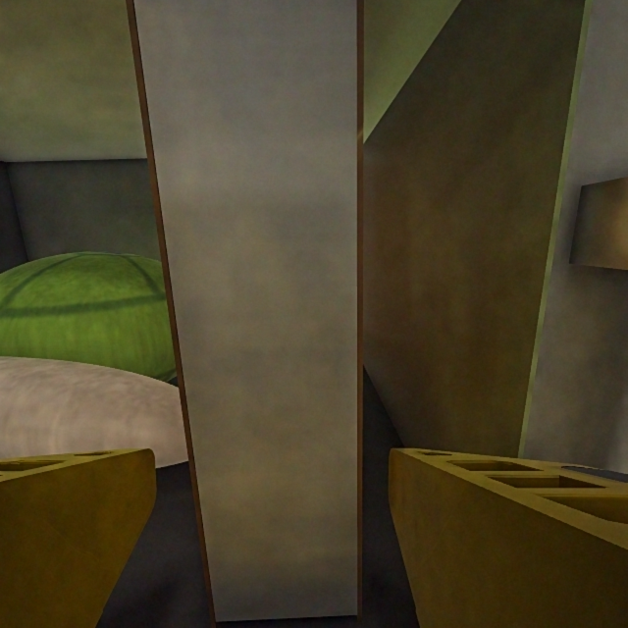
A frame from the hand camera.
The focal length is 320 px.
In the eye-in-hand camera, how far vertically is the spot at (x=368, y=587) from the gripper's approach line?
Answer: down by 4.6 centimeters
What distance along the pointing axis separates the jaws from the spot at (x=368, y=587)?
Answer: ~1.6 centimeters
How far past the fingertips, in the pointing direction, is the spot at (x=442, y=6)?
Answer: ~5.0 centimeters
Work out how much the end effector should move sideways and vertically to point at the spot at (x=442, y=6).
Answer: right by 5.6 centimeters, then up by 14.5 centimeters
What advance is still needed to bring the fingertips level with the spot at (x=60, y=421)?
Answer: ~4.3 centimeters
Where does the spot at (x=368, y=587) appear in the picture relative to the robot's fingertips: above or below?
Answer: below
